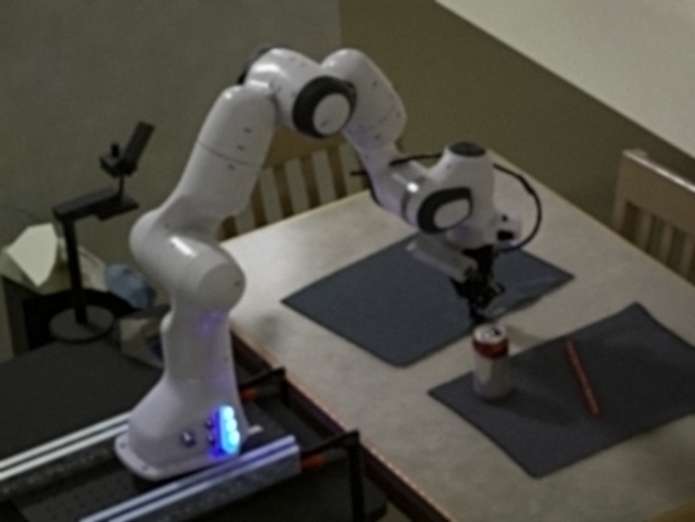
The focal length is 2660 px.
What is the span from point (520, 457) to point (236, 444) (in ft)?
1.545

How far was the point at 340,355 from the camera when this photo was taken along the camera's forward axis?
4691 millimetres

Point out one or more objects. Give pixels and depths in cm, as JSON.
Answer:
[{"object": "blue placemat", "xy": [658, 375], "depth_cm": 456.0}, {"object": "blue cloth", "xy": [129, 288], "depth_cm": 523.0}, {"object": "can", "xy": [492, 372], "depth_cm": 449.3}]

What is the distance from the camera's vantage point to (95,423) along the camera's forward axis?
4.607 meters

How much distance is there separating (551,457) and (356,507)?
44.8 centimetres

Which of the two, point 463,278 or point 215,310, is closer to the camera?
point 215,310

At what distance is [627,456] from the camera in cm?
437.0

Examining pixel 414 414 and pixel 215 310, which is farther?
pixel 414 414

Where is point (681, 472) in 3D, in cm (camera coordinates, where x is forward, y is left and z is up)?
(432.1, -54.3, -34.3)

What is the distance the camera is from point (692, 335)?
15.320 ft

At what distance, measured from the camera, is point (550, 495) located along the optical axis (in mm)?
4291

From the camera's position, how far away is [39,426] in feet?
15.124

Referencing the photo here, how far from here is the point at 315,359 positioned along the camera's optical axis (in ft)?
15.367

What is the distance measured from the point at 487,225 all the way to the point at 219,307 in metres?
0.603

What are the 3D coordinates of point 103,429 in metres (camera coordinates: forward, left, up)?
(4.491, 0.412, -0.284)

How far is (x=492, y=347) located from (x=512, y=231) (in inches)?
9.20

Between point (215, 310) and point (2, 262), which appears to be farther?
point (2, 262)

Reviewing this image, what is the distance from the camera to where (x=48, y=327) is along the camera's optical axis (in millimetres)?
5311
